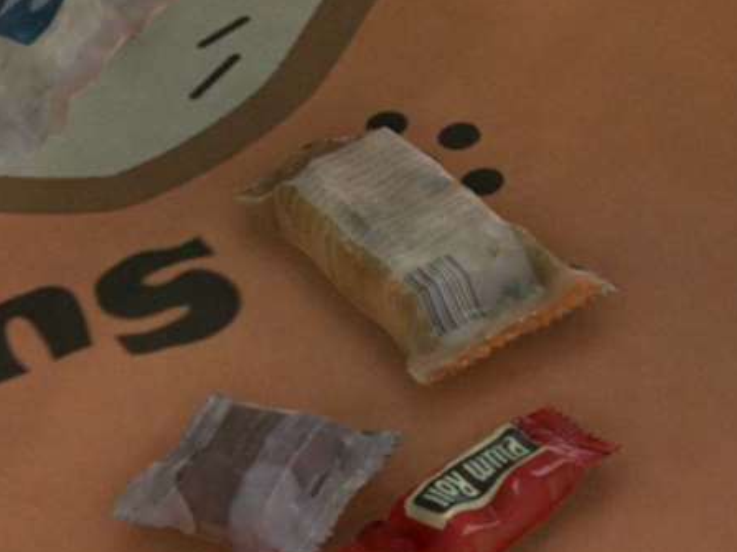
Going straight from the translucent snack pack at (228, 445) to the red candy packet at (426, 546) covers 5.1 cm.
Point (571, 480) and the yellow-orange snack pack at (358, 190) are 10.1 cm apart.
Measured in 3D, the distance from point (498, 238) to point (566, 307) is 2.2 cm.
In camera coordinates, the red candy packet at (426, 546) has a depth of 77.7 cm.
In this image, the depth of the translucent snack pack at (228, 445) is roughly 79.5 cm.
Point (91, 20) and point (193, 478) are 11.0 cm apart.
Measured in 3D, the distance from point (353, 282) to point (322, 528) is 8.0 cm.
